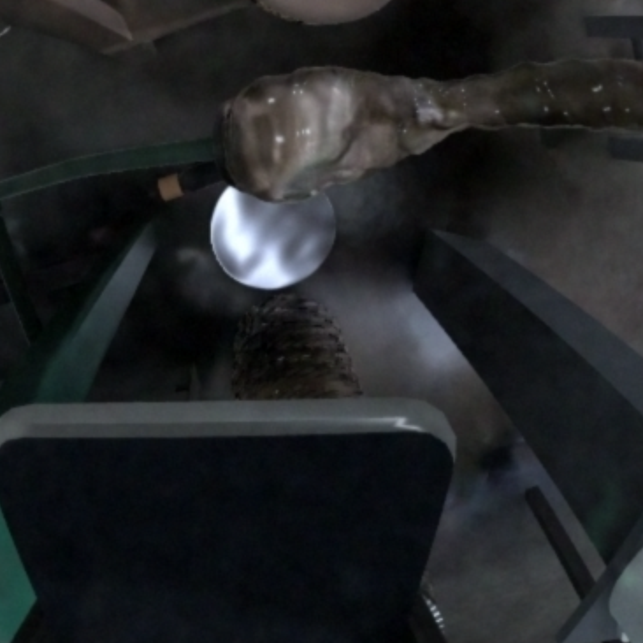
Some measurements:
The camera sees the surface at [397, 534] at a depth of 8.5 cm.
Of the two, the surface at [67, 557] and the lumpy brown rod @ [294, 148], the farther is the lumpy brown rod @ [294, 148].
In camera coordinates, the surface at [273, 223] has a depth of 100.7 cm.
The camera sees the surface at [109, 476] at a depth of 7.3 cm.
The depth gap between the surface at [440, 304] and the farther surface at [614, 236] is 17.1 cm.
